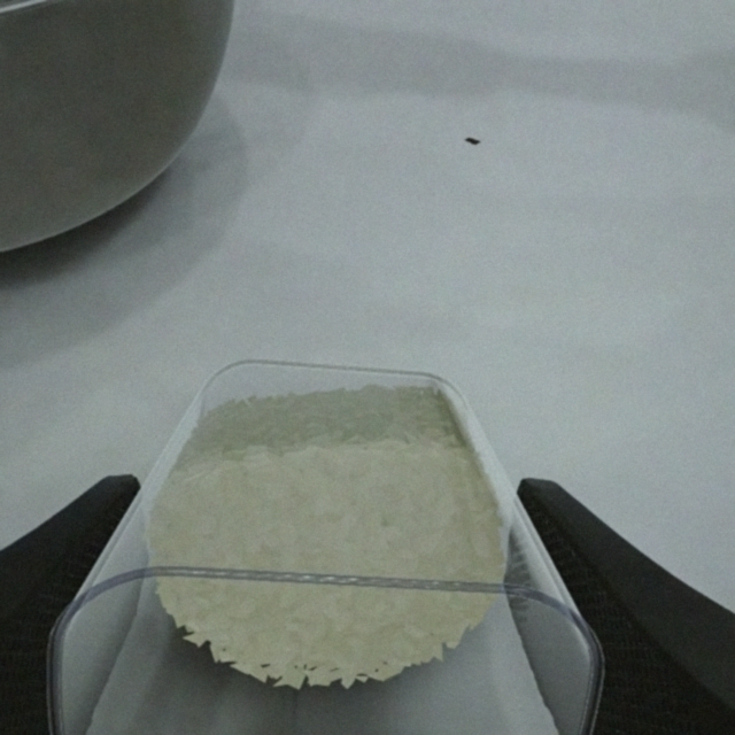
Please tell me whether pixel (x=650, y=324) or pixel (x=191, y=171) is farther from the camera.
Pixel (x=191, y=171)
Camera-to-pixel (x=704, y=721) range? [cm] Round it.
6 centimetres
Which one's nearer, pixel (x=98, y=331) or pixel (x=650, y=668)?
Pixel (x=650, y=668)
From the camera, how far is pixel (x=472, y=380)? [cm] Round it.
21 centimetres
